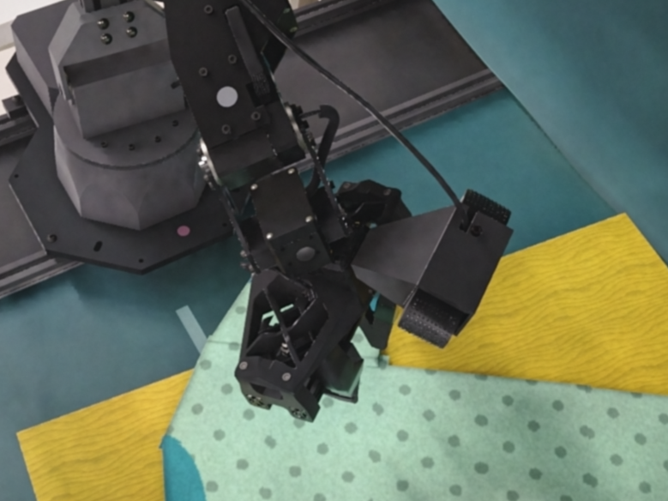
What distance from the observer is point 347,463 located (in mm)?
703

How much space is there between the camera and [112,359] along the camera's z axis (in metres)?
0.854

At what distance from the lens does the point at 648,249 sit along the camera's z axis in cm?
83.0

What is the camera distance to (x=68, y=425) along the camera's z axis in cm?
71.3

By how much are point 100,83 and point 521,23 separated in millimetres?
434

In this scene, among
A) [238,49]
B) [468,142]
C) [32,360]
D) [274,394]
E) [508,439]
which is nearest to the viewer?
[238,49]

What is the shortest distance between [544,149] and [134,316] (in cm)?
42.9

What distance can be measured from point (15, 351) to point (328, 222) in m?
0.421

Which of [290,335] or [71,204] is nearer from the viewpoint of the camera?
[290,335]

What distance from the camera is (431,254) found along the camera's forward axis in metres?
0.524

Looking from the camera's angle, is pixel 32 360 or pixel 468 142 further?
pixel 468 142

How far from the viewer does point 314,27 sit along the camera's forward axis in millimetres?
1099

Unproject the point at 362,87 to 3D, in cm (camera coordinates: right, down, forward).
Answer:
(2.9, -16.7, 105.7)

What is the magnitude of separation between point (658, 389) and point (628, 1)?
1.113 ft

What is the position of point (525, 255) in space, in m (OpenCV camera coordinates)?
(0.151, 0.004, 0.820)

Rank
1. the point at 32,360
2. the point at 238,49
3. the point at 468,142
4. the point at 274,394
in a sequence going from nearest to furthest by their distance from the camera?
1. the point at 238,49
2. the point at 274,394
3. the point at 32,360
4. the point at 468,142

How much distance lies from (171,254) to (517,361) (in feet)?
0.986

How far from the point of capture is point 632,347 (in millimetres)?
775

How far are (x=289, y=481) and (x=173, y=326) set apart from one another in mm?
230

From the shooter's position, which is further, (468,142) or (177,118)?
(468,142)

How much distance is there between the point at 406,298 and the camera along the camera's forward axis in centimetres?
52.9

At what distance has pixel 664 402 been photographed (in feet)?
2.441

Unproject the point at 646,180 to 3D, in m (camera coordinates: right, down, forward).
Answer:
(0.284, -0.063, 0.949)
